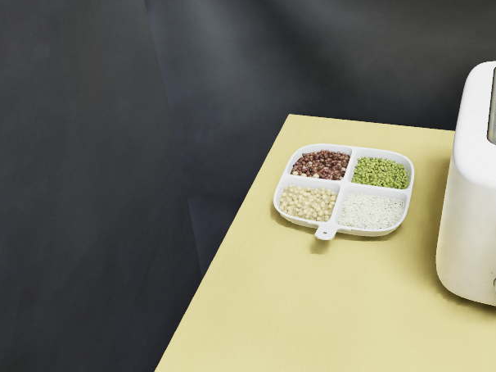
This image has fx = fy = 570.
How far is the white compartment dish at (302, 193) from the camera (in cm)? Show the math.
Real size ≈ 16.2 cm
Edges: (277, 186), (410, 200)
Apparent size = √((410 − 277)² + (200 − 186)²) = 134 px
Depth = focal length × real size ÷ apparent size = 570 × 16.2 ÷ 134 = 68.9 cm
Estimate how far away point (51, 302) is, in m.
0.79
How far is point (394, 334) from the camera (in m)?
0.56
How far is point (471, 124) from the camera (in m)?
0.55
